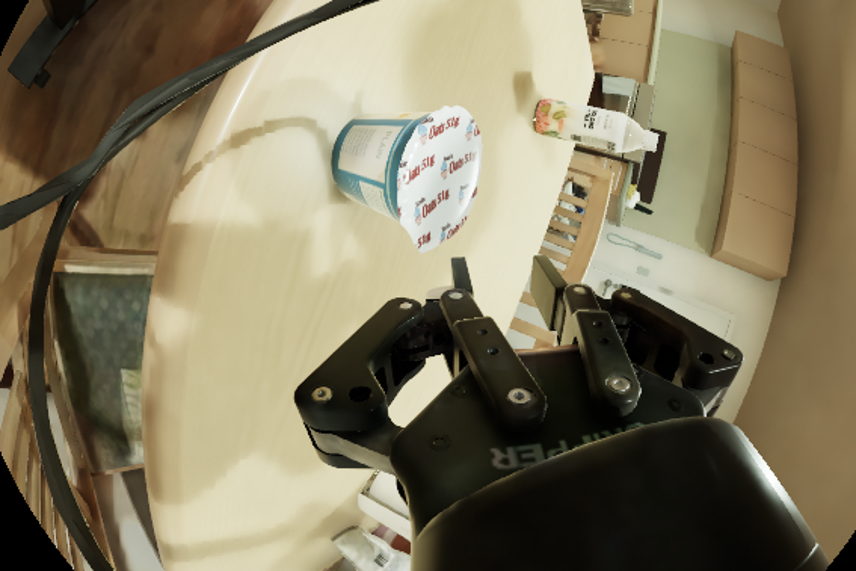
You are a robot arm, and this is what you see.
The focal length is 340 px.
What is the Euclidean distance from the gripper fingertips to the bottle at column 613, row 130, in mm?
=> 414 mm.
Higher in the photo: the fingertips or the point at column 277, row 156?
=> The point at column 277, row 156.
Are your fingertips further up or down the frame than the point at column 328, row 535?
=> Up.
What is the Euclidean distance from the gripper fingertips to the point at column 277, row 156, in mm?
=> 158 mm.
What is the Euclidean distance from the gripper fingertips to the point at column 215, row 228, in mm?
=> 170 mm.
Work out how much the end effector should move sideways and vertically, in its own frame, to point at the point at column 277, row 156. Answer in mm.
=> 135 mm left, 59 mm up.
